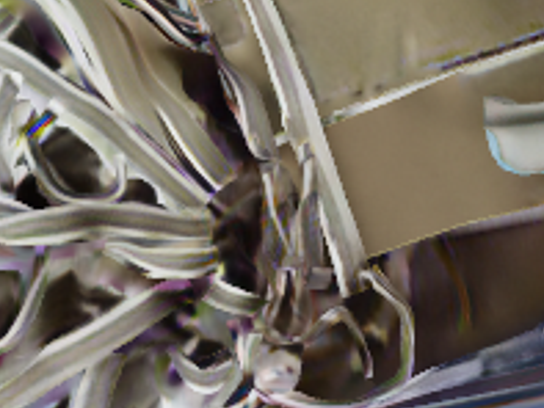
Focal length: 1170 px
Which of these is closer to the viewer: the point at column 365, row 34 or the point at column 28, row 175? point at column 28, row 175
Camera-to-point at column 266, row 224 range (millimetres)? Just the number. 781
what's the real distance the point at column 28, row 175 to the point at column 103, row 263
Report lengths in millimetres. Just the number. 72
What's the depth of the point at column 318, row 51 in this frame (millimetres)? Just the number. 840
